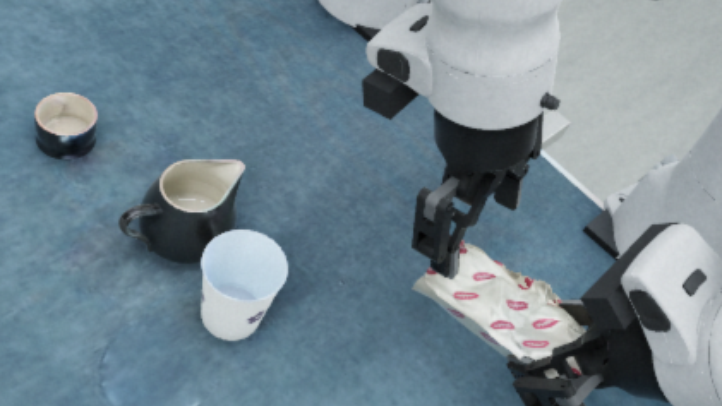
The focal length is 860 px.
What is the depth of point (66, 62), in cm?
92.2
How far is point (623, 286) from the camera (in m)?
0.564
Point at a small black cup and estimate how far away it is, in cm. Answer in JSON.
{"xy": [59, 119], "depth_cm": 86.1}
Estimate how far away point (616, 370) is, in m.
0.612
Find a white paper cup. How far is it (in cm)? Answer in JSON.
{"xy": [235, 305], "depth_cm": 70.4}
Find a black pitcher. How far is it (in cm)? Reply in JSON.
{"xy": [168, 213], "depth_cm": 75.3}
